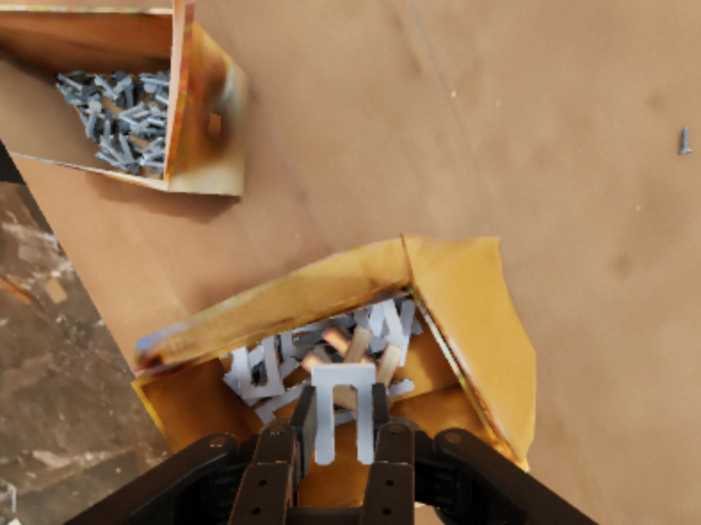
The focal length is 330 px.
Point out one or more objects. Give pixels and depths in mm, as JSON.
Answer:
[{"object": "u-shaped packer", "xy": [363, 410], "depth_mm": 152}]

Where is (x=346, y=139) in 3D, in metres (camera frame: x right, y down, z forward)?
(-0.002, -0.084, 0.239)

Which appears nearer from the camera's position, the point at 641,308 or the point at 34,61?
the point at 34,61

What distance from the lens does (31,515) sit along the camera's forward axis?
117.0cm

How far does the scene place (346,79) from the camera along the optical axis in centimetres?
23.5

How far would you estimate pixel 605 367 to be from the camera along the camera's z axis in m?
0.25

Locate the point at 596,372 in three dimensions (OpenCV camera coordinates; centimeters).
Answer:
(19.3, 8.7, 24.7)

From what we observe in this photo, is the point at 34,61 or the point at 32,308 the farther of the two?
the point at 32,308

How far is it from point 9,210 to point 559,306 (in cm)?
145.9

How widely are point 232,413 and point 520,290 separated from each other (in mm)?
230

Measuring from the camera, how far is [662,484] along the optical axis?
0.829 feet

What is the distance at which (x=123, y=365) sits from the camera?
1095 millimetres

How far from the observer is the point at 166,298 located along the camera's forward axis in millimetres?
254

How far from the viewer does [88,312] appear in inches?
42.60

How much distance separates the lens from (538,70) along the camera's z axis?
9.05 inches

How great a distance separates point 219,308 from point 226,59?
0.15 meters

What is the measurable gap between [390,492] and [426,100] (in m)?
0.23

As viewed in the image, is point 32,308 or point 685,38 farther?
point 32,308
